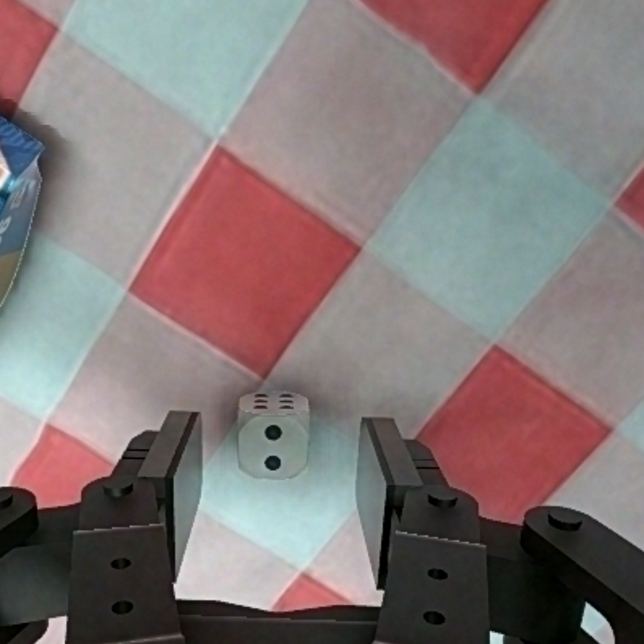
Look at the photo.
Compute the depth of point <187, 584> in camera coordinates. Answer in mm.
roughly 187 millimetres
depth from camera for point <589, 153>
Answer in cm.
roughly 16.6 centimetres
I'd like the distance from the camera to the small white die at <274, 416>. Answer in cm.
roughly 15.9 centimetres
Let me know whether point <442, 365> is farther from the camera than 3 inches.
yep
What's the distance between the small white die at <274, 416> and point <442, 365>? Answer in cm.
roughly 4.6 centimetres
